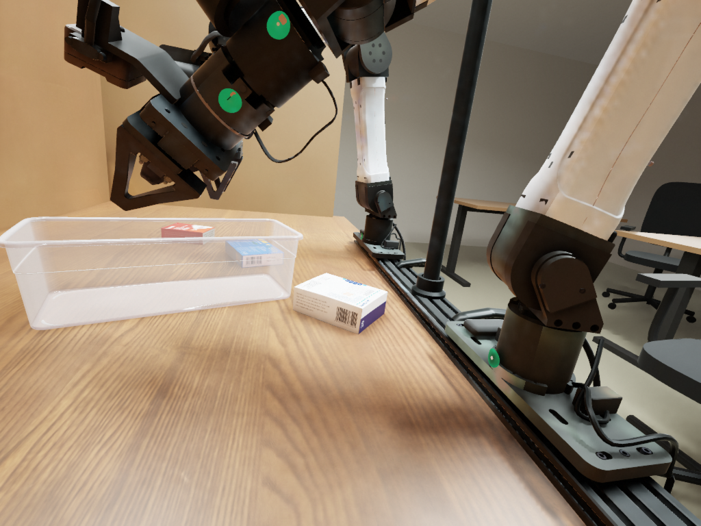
Prompt: Please tell me whether the clear plastic container near x=211, y=269 or the spot at x=582, y=190 is farther from the camera. Use a full sentence.
Response: Of the clear plastic container near x=211, y=269 and the spot at x=582, y=190, the more remote from the camera is the clear plastic container near x=211, y=269.

Prompt: Please tell me the depth of the spot at x=282, y=357 as seen from the camera. (in metres) Use a full sentence.
Response: Seen from the camera, the spot at x=282, y=357 lies at a depth of 0.348 m.

Prompt: Is the spot at x=273, y=461 more than 0.1 m from where the picture was taken?
Response: yep

Prompt: Please report the distance between the lens and the spot at x=587, y=287. (in metres) Use a full sentence.
Response: The distance between the lens and the spot at x=587, y=287 is 0.231 m.

